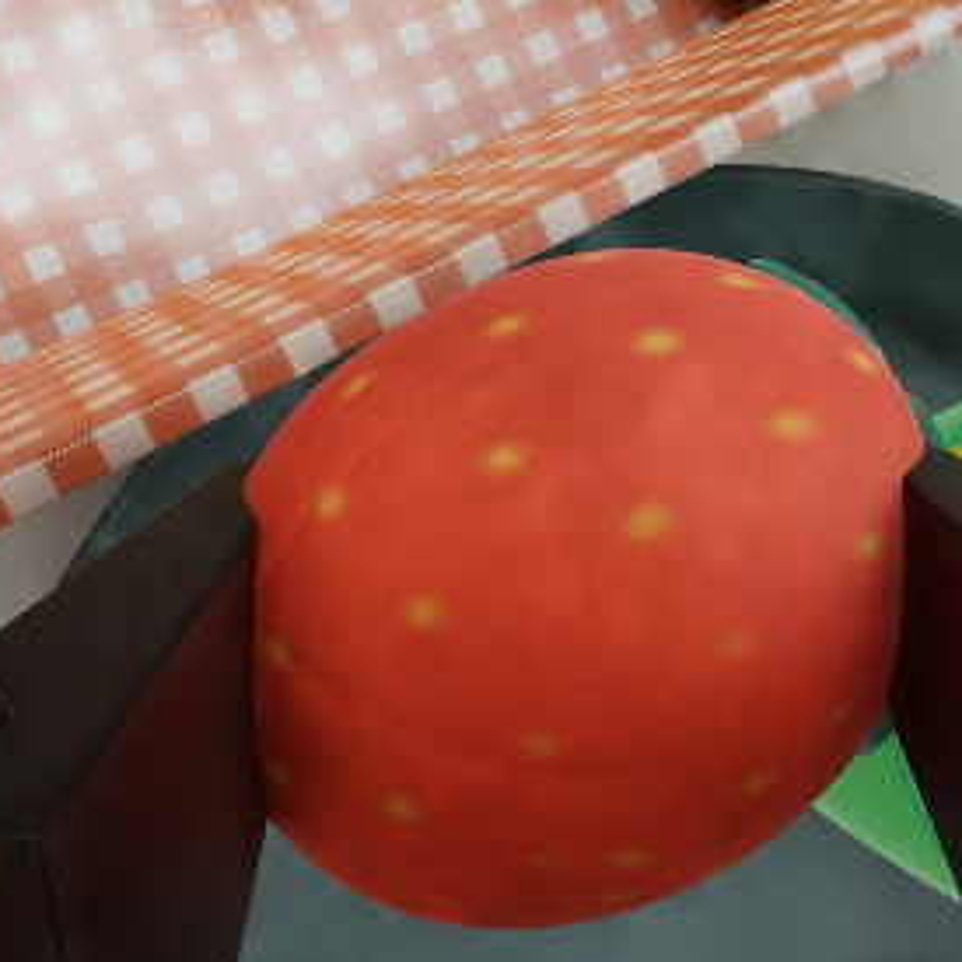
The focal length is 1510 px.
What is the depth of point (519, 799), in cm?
9.2
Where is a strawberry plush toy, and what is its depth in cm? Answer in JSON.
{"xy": [561, 505], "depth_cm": 9.0}
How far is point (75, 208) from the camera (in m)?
0.241
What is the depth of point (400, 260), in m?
0.167
